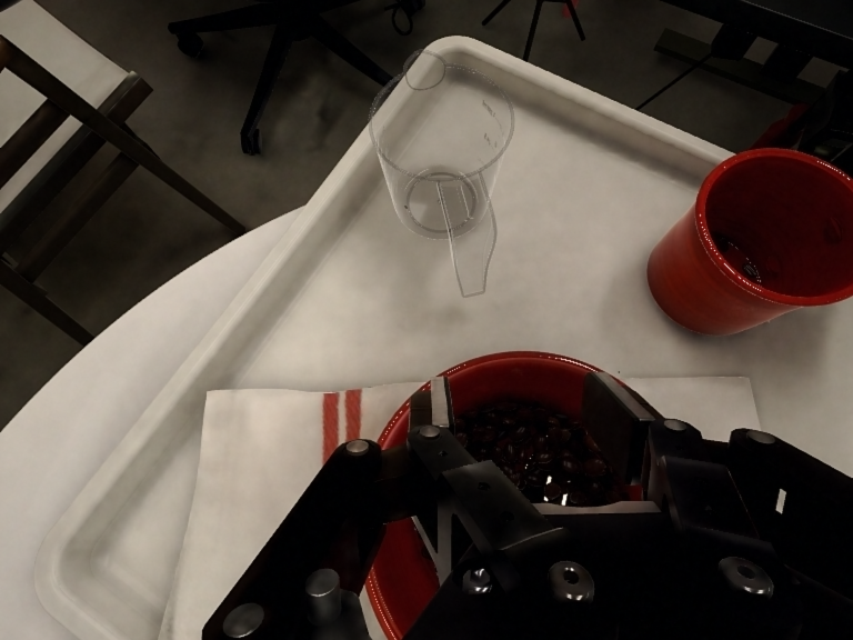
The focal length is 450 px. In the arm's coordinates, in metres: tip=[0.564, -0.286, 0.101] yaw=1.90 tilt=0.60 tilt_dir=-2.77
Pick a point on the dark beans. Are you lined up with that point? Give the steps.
Dark beans: at (553, 488)
Spot straight below the gripper: (486, 423)
Gap right in the picture ≈ 0.033 m
Gap up in the picture ≈ -0.036 m
Picture right, in the arm's axes = (cos(yaw), sin(yaw)) = (cos(1.90), sin(1.90)) = (-0.323, 0.946)
Picture up, in the arm's axes = (-sin(yaw), cos(yaw)) = (-0.946, -0.323)
Move = gap right · picture right + gap up · picture up = 0.033 · (-0.323, 0.946) + (-0.036) · (-0.946, -0.323) = (0.023, 0.043) m
Goal = tip + move = (0.564, -0.286) + (0.023, 0.043) = (0.587, -0.243) m
Distance to move = √(0.023² + 0.043²) = 0.049 m
Lined up (within 0.02 m)? 0.049 ≥ 0.02, so no
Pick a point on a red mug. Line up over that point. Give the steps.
Red mug: at (812, 247)
Spot straight below the gripper: (486, 423)
Gap right in the picture ≈ 0.195 m
Gap up in the picture ≈ 0.093 m
Picture right, in the arm's axes = (cos(yaw), sin(yaw)) = (cos(1.90), sin(1.90)) = (-0.323, 0.946)
Picture up, in the arm's axes = (-sin(yaw), cos(yaw)) = (-0.946, -0.323)
Move = gap right · picture right + gap up · picture up = 0.195 · (-0.323, 0.946) + 0.093 · (-0.946, -0.323) = (-0.151, 0.154) m
Goal = tip + move = (0.564, -0.286) + (-0.151, 0.154) = (0.413, -0.132) m
Distance to move = √((-0.151)² + 0.154²) = 0.216 m
Already lined up (within 0.02 m)? 0.216 ≥ 0.02, so no
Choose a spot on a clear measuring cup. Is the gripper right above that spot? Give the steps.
Clear measuring cup: at (433, 133)
Spot straight below the gripper: (486, 423)
Gap right in the picture ≈ -0.024 m
Gap up in the picture ≈ 0.198 m
Picture right, in the arm's axes = (cos(yaw), sin(yaw)) = (cos(1.90), sin(1.90)) = (-0.323, 0.946)
Picture up, in the arm's axes = (-sin(yaw), cos(yaw)) = (-0.946, -0.323)
Move = gap right · picture right + gap up · picture up = -0.024 · (-0.323, 0.946) + 0.198 · (-0.946, -0.323) = (-0.180, -0.087) m
Goal = tip + move = (0.564, -0.286) + (-0.180, -0.087) = (0.384, -0.373) m
Distance to move = √((-0.180)² + (-0.087)²) = 0.200 m
Lined up (within 0.02 m)? 0.200 ≥ 0.02, so no
